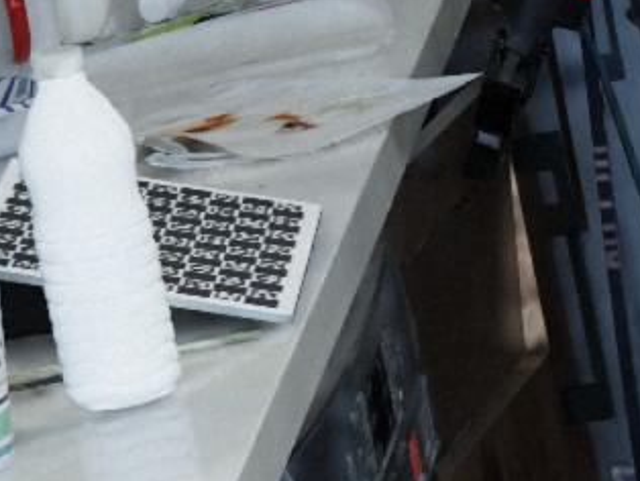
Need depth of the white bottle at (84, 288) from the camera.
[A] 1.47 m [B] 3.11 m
[B] 3.11 m
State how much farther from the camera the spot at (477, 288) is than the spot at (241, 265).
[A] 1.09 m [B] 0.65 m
[B] 0.65 m
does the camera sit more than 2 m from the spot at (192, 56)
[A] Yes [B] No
[A] Yes
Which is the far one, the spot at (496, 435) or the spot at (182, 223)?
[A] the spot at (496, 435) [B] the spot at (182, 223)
[A] the spot at (496, 435)
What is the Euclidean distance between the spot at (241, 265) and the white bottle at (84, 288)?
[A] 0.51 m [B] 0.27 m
[B] 0.27 m
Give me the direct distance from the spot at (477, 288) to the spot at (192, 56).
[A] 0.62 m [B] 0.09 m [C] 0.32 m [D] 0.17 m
[C] 0.32 m
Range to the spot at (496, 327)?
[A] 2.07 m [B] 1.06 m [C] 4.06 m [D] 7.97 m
[C] 4.06 m
